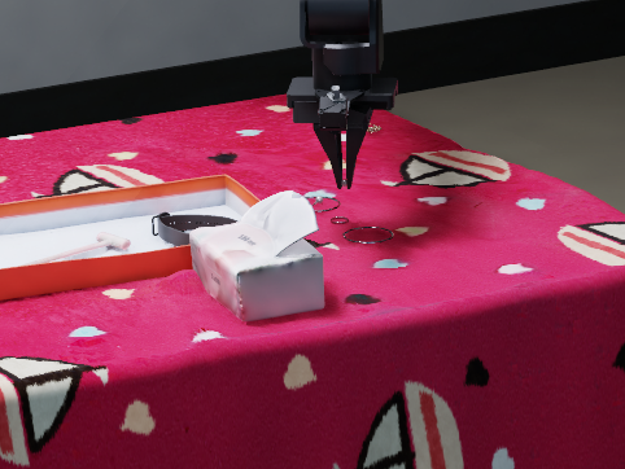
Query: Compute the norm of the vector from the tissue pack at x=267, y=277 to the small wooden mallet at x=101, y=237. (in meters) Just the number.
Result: 0.27
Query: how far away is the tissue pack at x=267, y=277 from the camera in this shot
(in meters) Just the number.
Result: 2.78
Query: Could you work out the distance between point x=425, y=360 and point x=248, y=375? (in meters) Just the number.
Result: 0.18
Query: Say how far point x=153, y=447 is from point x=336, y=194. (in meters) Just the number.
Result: 0.52
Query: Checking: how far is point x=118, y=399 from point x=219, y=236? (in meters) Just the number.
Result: 0.23
